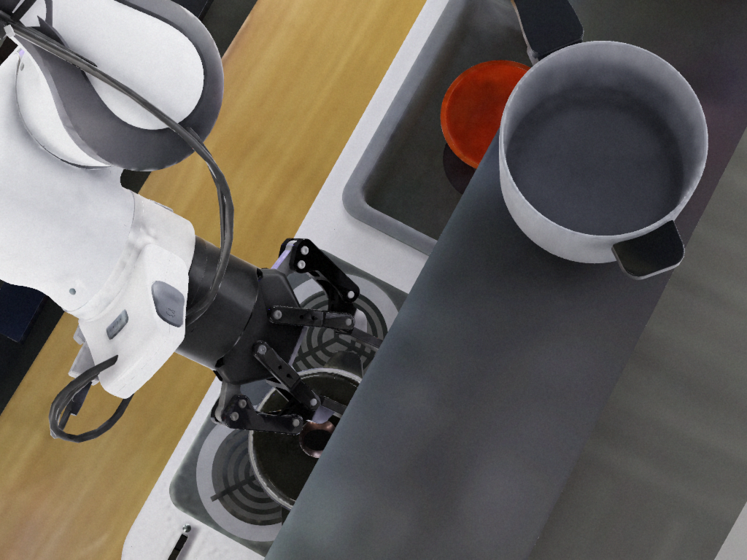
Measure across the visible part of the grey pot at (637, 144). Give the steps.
Physical span ≈ 13.5 cm
Edges: (593, 263), (612, 41)
Span in the image = √((612 − 593)² + (263 − 41)²) = 223 px
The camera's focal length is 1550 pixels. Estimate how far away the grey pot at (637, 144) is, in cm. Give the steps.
Distance = focal length × physical span ÷ span in the image = 1550 × 13.5 ÷ 223 = 93.8 cm
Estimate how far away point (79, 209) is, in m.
0.95
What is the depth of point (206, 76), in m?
0.89
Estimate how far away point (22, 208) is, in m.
0.92
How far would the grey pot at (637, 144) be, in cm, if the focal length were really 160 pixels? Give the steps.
Distance = focal length × physical span ÷ span in the image = 160 × 13.5 ÷ 223 = 9.7 cm
